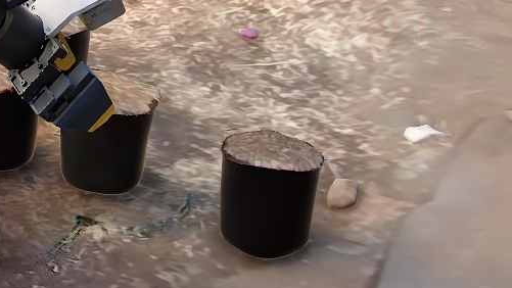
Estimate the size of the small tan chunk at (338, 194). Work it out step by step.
Actual span: about 3.1 cm
Edge pixels: (327, 194), (357, 194)
Span in pixels = 357 - 327 = 30 px
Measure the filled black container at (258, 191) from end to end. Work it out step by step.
Actual span: about 12.4 cm
Edge pixels: (249, 255), (278, 132)
Span in pixels = sqrt((278 - 249)^2 + (255 - 132)^2) = 126 px
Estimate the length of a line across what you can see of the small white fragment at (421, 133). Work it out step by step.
Actual span: about 3.6 cm
Edge pixels: (404, 136), (438, 131)
Span in pixels = sqrt((438 - 404)^2 + (136 - 131)^2) = 34 px
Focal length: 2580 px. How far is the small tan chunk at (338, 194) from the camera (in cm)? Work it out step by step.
Distance = focal length * actual span / span in pixels = 2580 * 3.1 / 30 = 266.6 cm
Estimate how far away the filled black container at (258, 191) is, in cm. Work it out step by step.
Distance = focal length * actual span / span in pixels = 2580 * 12.4 / 126 = 253.9 cm
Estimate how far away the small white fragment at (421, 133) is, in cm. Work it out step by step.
Distance = focal length * actual span / span in pixels = 2580 * 3.6 / 34 = 273.2 cm
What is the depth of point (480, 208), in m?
2.594
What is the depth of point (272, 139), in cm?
252.7
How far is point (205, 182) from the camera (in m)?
2.642
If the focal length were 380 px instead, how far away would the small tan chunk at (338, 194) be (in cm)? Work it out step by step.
Distance = focal length * actual span / span in pixels = 380 * 3.1 / 30 = 39.3 cm
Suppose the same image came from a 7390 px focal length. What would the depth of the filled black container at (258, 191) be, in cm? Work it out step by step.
Distance = focal length * actual span / span in pixels = 7390 * 12.4 / 126 = 727.3 cm
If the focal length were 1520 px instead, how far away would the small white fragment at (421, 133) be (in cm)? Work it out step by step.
Distance = focal length * actual span / span in pixels = 1520 * 3.6 / 34 = 160.9 cm
